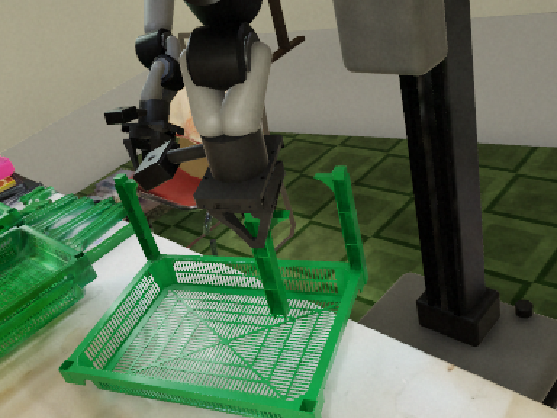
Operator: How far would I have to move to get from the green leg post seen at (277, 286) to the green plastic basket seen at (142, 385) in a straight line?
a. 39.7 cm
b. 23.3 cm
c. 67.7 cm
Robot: b.
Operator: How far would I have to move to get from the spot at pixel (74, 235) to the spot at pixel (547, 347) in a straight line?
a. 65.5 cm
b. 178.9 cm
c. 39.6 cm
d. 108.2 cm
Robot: d.
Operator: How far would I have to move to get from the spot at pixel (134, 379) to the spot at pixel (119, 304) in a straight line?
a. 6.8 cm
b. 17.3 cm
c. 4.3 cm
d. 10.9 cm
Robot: b.
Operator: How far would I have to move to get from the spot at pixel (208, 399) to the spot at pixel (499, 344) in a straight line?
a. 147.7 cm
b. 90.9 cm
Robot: b.
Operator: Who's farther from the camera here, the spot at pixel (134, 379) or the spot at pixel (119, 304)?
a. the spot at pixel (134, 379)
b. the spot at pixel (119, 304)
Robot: b.
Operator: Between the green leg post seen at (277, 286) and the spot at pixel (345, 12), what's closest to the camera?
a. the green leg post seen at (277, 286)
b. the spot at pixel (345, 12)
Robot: a.
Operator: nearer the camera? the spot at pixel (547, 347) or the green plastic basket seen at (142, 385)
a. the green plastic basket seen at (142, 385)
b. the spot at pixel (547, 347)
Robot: a.
